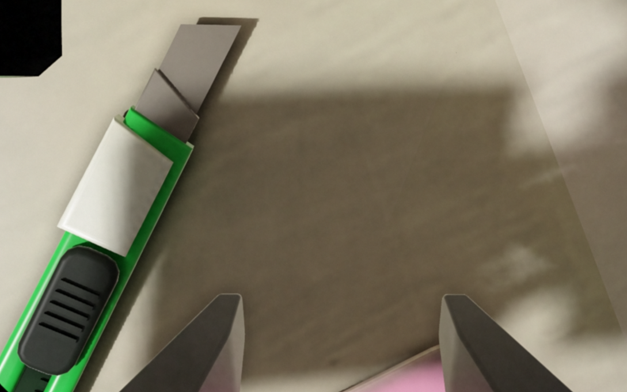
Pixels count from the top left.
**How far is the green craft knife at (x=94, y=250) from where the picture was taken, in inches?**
Approx. 5.4 inches

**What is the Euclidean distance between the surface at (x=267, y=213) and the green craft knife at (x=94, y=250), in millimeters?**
Approx. 37 millimeters

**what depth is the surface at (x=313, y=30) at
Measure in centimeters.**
Approx. 14.4 centimeters

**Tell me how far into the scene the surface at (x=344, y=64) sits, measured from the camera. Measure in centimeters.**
Approx. 14.6 centimeters

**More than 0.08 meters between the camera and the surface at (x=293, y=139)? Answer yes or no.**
Yes

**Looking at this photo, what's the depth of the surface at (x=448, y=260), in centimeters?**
Approx. 15.9 centimeters

